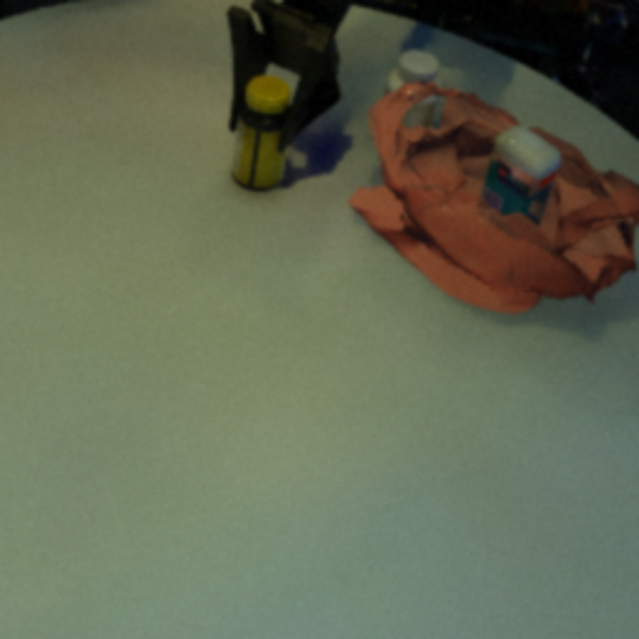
<question>Along the viewing direction, how far away is the orange plastic bag seen at (428, 163)?</question>
<answer>That's 1.19 metres.</answer>
<question>distance camera the bottle seen at (254, 143)</question>
<answer>Depth: 1.15 metres.</answer>
<question>Is pixel (564, 67) set back farther from the camera than pixel (188, 301)?</question>
<answer>yes</answer>
<question>between pixel (608, 330) and pixel (404, 505) which is further from camera</question>
<answer>Pixel (608, 330), it's more distant.</answer>
